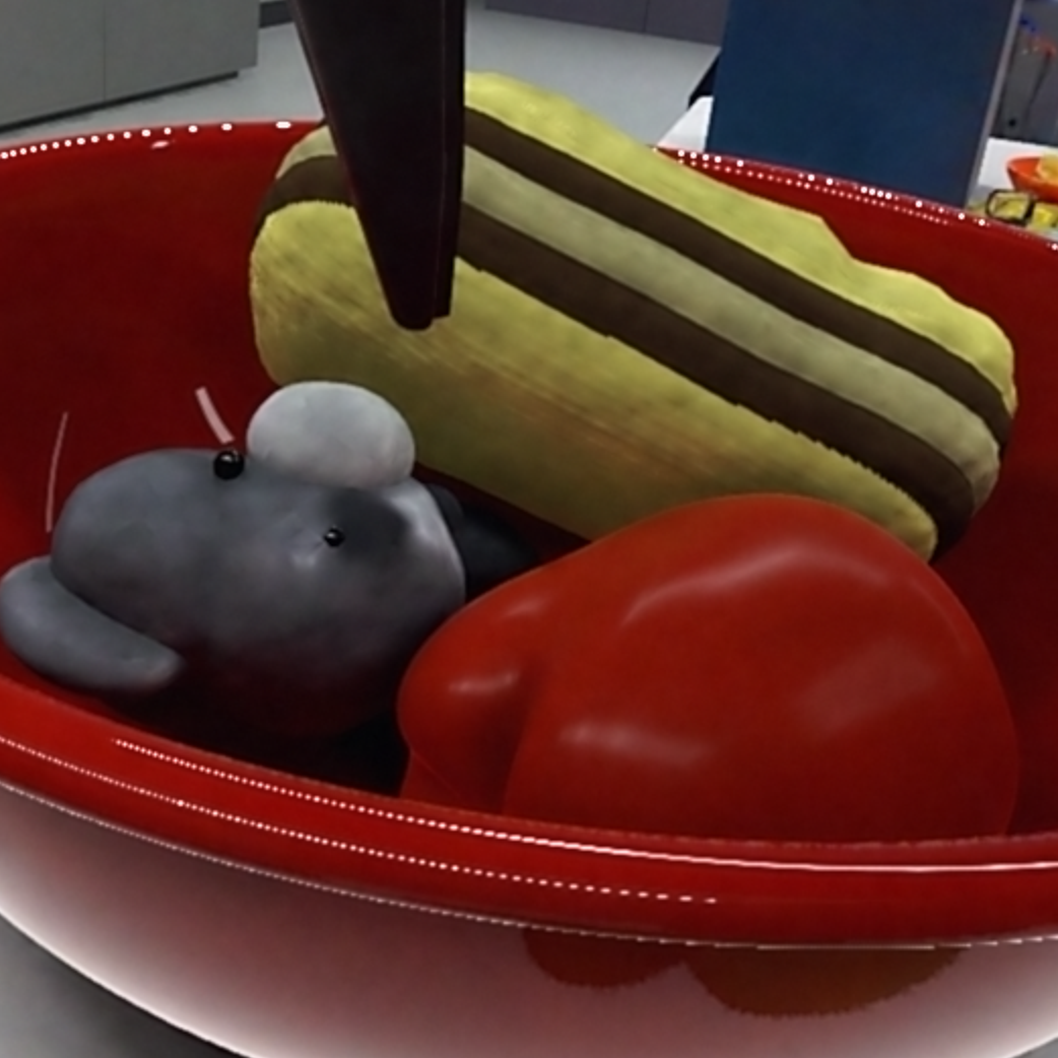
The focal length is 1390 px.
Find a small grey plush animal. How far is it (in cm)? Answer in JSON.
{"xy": [350, 583], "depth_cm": 12.1}
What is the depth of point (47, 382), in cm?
17.3
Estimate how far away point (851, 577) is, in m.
0.12
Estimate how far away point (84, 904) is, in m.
0.08
